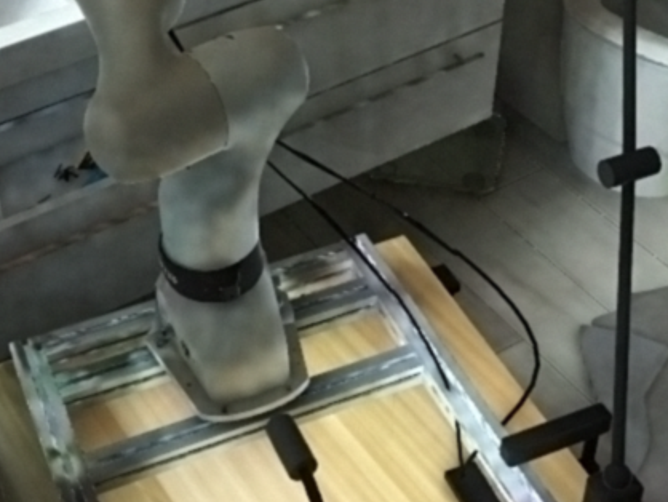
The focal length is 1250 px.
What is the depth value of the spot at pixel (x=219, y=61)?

It's about 1.26 m away.

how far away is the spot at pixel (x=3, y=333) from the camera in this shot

Looks like 1.72 m.

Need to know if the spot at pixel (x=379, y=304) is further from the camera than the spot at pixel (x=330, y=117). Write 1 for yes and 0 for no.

0

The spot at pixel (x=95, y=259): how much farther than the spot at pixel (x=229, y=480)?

0.33 m, approximately.

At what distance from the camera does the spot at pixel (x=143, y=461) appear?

The depth is 1.39 m.

